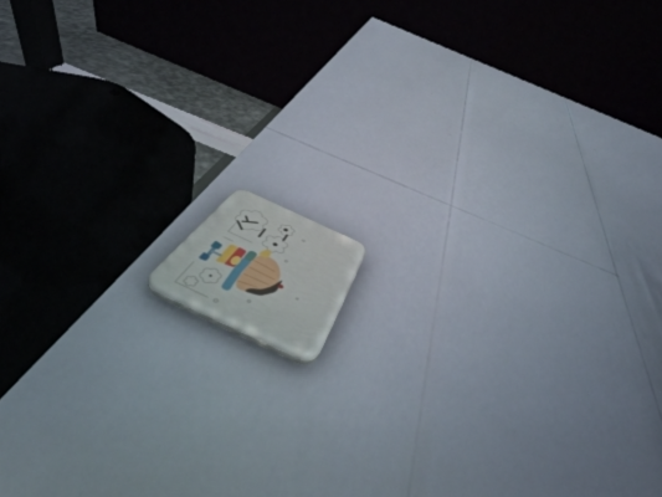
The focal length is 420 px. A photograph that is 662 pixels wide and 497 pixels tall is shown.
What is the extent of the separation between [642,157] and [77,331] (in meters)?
0.40

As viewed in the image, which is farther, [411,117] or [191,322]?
[411,117]

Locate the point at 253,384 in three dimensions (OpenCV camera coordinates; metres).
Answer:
(-0.022, 0.038, 0.120)

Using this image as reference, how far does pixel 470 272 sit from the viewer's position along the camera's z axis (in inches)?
6.97

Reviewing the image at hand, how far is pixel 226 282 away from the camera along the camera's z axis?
134 mm

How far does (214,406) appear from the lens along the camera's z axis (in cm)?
11.3

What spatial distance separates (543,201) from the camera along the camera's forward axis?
236 mm

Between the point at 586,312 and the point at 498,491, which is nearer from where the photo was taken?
the point at 498,491

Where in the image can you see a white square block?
(235, 271)

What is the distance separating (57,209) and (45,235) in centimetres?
3.3

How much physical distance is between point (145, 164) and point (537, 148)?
0.39 meters

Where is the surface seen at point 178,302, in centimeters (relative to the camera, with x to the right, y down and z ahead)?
(-4.5, 1.6, 12.9)

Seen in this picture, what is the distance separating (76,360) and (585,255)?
22.0 cm

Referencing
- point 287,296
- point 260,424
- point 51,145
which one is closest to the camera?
point 260,424

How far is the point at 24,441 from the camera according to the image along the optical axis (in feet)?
0.32

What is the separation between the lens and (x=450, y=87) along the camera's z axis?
321 mm

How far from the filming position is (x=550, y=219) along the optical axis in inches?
8.86

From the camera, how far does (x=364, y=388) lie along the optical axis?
0.419 feet
